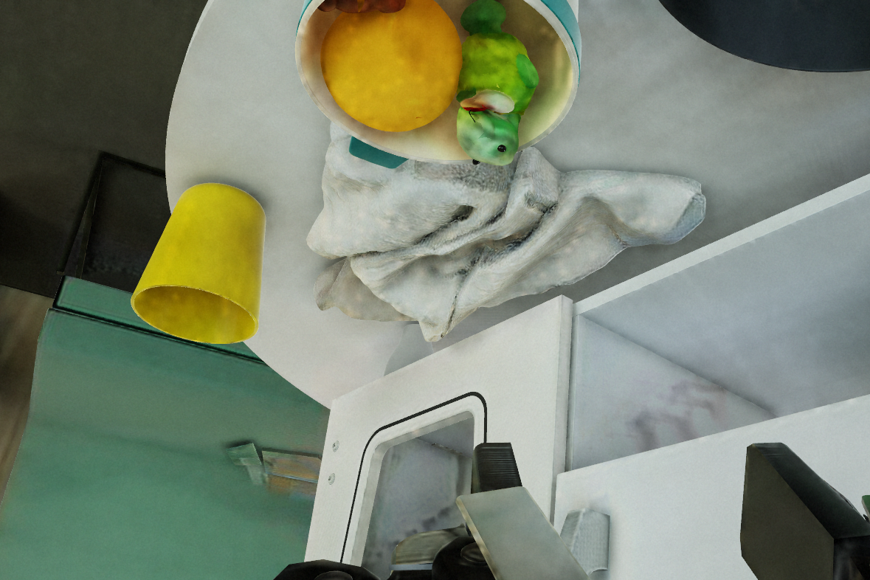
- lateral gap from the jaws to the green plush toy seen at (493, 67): Left 0.010 m
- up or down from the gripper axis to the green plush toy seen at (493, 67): Up
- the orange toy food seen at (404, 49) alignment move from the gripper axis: Left 0.050 m, up 0.082 m
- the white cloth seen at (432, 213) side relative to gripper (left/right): Left
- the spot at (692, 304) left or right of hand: Right
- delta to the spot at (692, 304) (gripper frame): Right 0.106 m, down 0.054 m, forward 0.367 m
